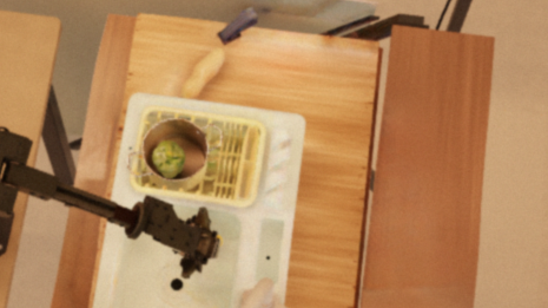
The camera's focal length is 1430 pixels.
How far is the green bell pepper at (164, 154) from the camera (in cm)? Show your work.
True size: about 5.3 cm
Edges: (156, 146), (181, 170)
Size in pixels = sqrt((181 - 156)^2 + (170 - 146)^2) = 35 px
Distance = focal length * true size / size in pixels = 1430 * 5.3 / 35 = 216.5 cm
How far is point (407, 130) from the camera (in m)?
2.073
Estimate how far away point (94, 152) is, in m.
2.183
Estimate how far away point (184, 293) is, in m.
2.049
